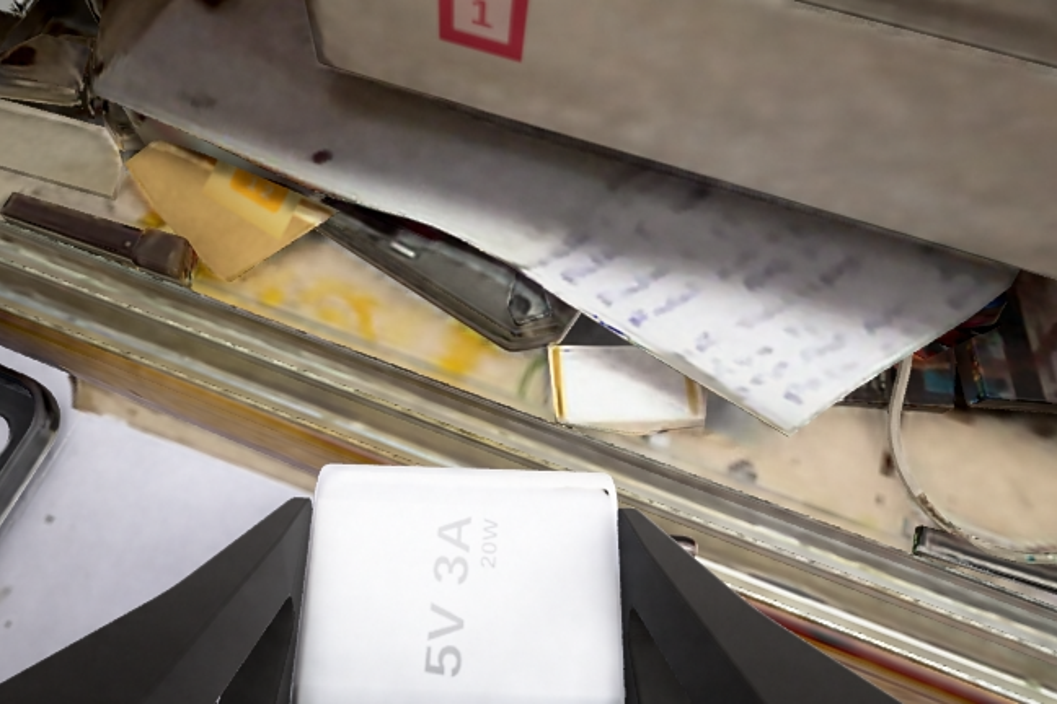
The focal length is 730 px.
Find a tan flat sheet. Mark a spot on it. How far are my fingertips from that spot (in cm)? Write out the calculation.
Where the fingertips would meet: pixel (463, 534), depth ~ 11.4 cm
Tan flat sheet: pixel (196, 186), depth ~ 19.2 cm
Ahead = object depth - fingertip depth = 19.2 - 11.4 = 7.8 cm
Right of the fingertips ~ -6.9 cm
Down from the fingertips ~ -7.2 cm
Distance = sqrt(ahead**2 + right**2 + down**2) = sqrt(7.8**2 + (-6.9)**2 + (-7.2)**2) = 12.7 cm
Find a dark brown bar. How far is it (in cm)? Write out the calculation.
Position in the image: (163, 259)
Opposite edges: (8, 198), (197, 266)
Apparent span = sqrt((197 - 8)**2 + (266 - 198)**2) = 201 px
True span ~ 5.4 cm
Depth = focal length * true span / apparent span = 730 * 5.4 / 201 = 19.6 cm
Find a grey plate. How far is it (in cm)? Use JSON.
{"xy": [26, 134], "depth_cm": 20.4}
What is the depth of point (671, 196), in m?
0.15
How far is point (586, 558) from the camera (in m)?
0.11
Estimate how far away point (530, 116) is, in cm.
15.3
